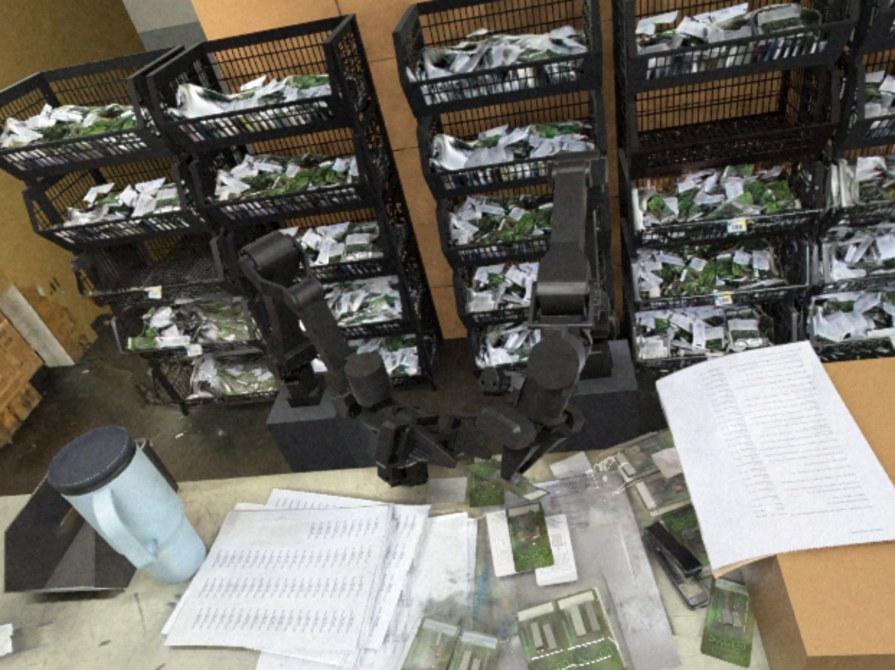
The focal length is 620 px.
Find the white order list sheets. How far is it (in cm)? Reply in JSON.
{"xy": [803, 479], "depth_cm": 70.3}
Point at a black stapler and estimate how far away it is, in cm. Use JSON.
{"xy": [688, 588], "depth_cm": 79.0}
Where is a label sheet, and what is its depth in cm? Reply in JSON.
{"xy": [375, 631], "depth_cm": 81.4}
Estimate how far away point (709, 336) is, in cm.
245.4
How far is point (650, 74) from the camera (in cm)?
173.5
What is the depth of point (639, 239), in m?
2.03
